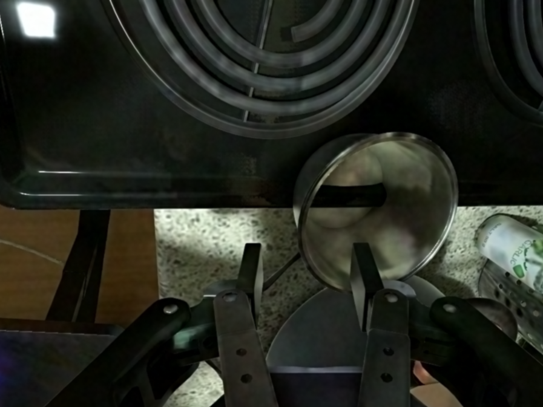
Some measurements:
wrist-cam vertical offset from the tool axis to the spice jar at (531,260) (cm)	down 8.3
side shift to align with the steel bowl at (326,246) (cm)	right 1.7
fingertip distance (pixel (252,7)) (cm)	14.0
